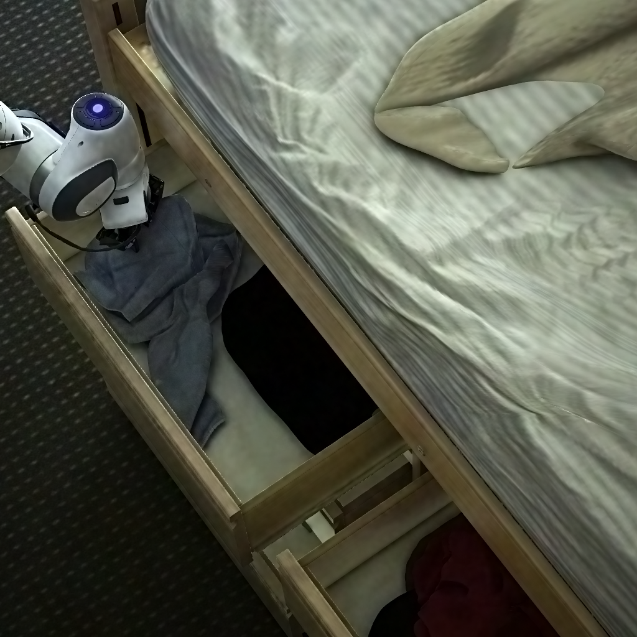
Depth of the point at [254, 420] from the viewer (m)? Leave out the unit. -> 2.48
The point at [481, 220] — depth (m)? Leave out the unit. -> 1.90
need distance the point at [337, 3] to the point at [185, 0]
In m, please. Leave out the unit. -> 0.21
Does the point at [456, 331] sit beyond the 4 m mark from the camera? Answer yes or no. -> No.
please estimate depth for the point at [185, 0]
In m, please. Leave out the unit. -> 2.12
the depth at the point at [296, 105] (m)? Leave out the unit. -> 1.99
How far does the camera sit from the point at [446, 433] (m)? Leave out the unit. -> 2.03
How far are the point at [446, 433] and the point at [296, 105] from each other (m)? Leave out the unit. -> 0.44
